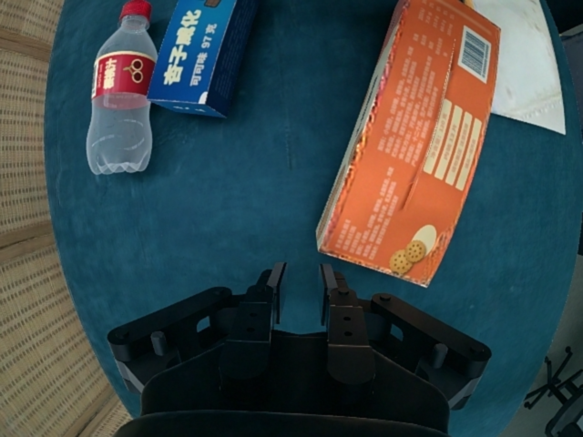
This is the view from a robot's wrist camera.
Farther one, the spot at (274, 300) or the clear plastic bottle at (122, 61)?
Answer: The clear plastic bottle at (122, 61) is deeper.
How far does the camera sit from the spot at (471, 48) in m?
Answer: It's roughly 0.126m from the lens.
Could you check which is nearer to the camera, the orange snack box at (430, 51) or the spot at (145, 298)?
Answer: The orange snack box at (430, 51).
